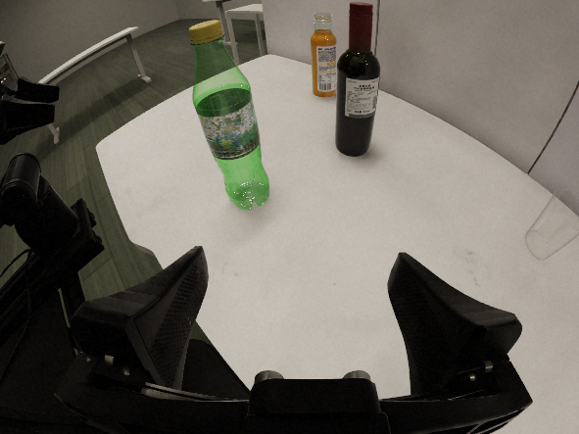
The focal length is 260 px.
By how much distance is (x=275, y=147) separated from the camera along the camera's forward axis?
0.442 meters

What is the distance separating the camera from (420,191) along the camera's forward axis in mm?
360

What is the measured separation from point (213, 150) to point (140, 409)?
0.271m

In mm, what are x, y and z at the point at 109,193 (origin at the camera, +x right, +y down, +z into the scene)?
(-1249, -163, 1533)

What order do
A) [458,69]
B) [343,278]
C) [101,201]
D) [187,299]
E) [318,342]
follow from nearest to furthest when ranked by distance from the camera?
[187,299], [318,342], [343,278], [458,69], [101,201]

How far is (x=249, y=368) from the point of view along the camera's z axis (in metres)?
0.241

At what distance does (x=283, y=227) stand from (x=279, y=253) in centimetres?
3.8

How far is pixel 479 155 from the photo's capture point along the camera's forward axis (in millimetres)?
401

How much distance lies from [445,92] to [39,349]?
870 millimetres

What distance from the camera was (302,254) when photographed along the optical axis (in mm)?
318

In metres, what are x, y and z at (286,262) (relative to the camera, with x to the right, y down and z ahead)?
(-0.004, 0.054, 0.313)

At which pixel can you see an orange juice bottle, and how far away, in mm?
[321, 41], 429 mm

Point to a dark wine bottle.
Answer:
(349, 98)

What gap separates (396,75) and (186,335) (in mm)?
599

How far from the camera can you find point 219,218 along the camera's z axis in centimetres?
36.0

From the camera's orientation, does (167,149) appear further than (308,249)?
Yes

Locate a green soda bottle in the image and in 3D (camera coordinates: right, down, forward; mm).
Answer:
(222, 116), at (-64, -98, 238)

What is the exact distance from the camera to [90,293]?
43.14 inches

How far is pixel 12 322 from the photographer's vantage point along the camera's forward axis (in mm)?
259

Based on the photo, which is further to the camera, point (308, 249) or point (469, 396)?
point (308, 249)

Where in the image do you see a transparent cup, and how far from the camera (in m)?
(555, 224), 0.217 m
